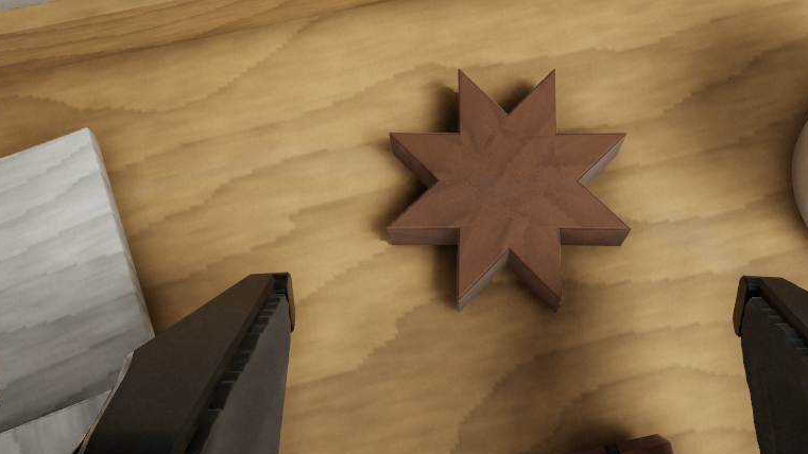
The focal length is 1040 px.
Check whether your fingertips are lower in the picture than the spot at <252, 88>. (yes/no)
Yes.
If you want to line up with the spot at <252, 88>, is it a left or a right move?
Hmm, left.
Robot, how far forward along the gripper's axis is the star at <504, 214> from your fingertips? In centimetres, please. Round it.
2 cm more.
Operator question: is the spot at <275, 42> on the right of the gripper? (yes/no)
No.
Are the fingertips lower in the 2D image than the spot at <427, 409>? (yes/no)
No.
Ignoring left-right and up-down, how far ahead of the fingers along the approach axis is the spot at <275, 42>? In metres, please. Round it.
Estimated 0.04 m.
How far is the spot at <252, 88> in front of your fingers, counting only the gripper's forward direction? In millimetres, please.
Approximately 37 mm.
